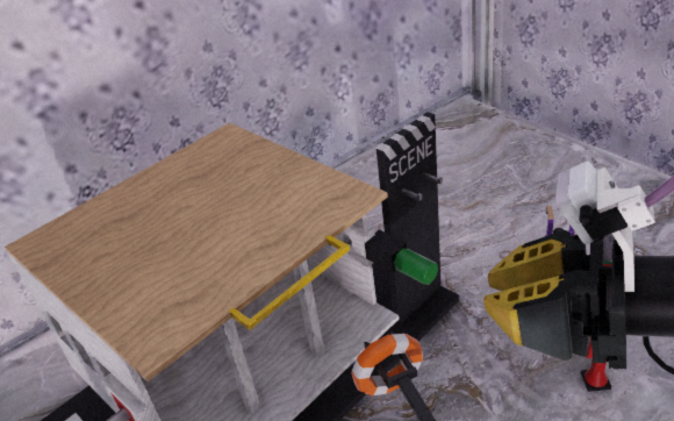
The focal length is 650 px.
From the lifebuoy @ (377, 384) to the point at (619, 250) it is 20.2 centimetres.
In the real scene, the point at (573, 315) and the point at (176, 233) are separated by 28.0 centimetres, point to point.
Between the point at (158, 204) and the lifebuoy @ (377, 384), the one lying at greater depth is the point at (158, 204).
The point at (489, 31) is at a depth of 94.0 centimetres.
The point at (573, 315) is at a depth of 44.7 centimetres.
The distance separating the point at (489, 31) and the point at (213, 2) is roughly 44.5 centimetres.
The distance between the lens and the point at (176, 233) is 44.4 centimetres.
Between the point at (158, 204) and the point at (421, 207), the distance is 22.3 centimetres.
